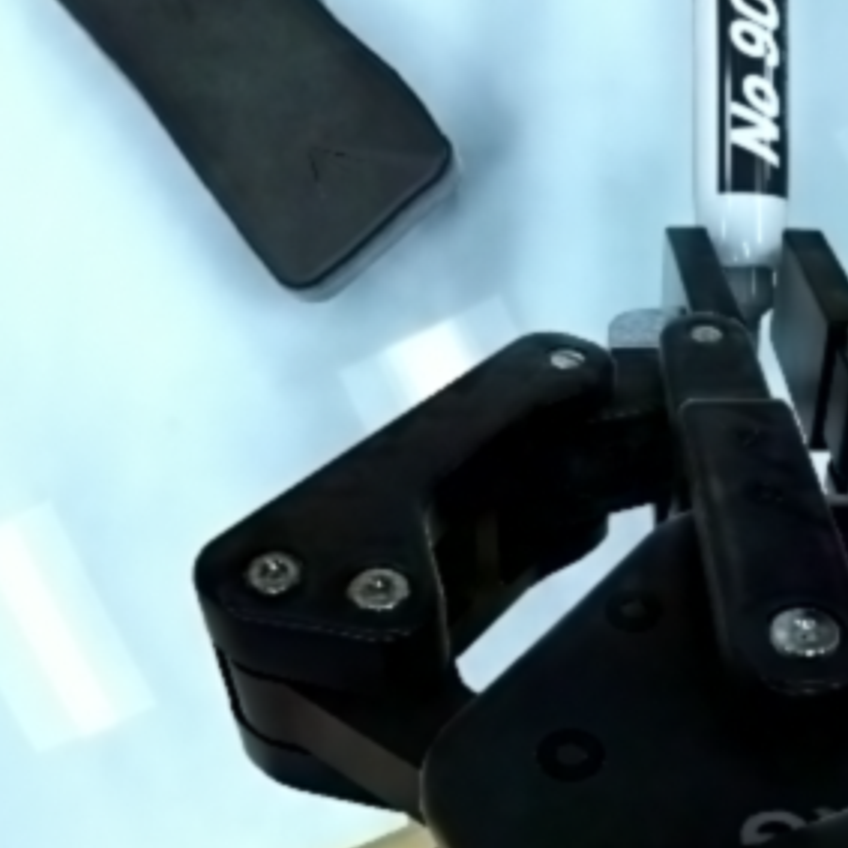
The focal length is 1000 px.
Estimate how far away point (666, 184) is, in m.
0.248
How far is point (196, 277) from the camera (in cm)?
23.5
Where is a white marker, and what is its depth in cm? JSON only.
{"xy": [753, 115], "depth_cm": 16.4}
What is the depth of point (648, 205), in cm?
24.7
